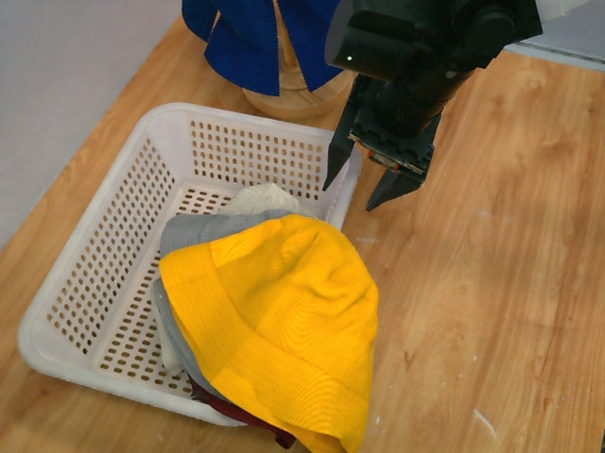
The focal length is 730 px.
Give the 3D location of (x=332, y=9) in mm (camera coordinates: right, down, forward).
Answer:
(34, -250, 842)

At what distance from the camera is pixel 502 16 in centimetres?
54.7

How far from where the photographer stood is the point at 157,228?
2.878 ft

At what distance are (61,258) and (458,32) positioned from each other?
0.444 metres

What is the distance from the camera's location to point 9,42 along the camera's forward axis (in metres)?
0.799

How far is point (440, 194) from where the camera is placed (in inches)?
35.43

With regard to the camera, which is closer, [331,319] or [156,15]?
[331,319]

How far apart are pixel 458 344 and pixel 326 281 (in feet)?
0.676

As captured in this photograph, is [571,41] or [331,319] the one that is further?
[571,41]

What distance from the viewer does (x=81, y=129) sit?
0.975m

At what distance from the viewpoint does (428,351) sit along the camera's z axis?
2.558 ft

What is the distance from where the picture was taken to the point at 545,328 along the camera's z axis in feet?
2.587

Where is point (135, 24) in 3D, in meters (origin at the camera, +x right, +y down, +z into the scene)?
(-0.234, -0.285, 1.024)

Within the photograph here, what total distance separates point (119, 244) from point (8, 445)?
0.235 m

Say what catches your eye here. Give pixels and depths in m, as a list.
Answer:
- blue hat (252, 37): 0.856 m
- white plastic basket (49, 352): 0.711 m
- yellow hat (252, 312): 0.669 m
- dark red hat (284, 441): 0.636 m

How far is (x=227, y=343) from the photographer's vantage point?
2.203 ft

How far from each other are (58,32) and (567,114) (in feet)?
2.153
